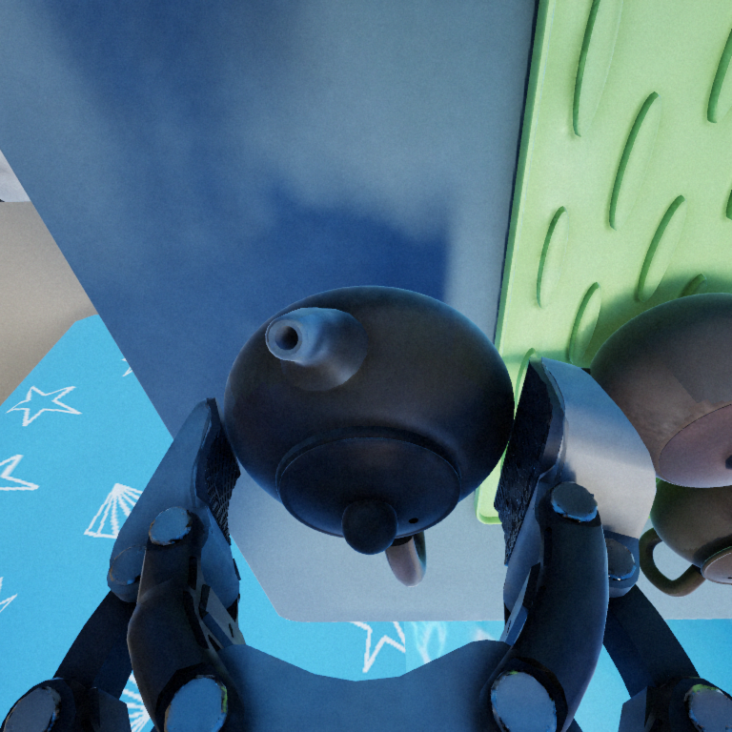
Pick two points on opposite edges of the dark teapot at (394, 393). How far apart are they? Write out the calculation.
Actual size ≈ 7.3 cm
Edge pixels: (224, 396), (513, 392)
Apparent size = √((513 - 224)² + (396 - 392)²) = 289 px
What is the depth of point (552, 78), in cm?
12.7
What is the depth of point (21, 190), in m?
0.55
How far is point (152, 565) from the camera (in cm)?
7.4
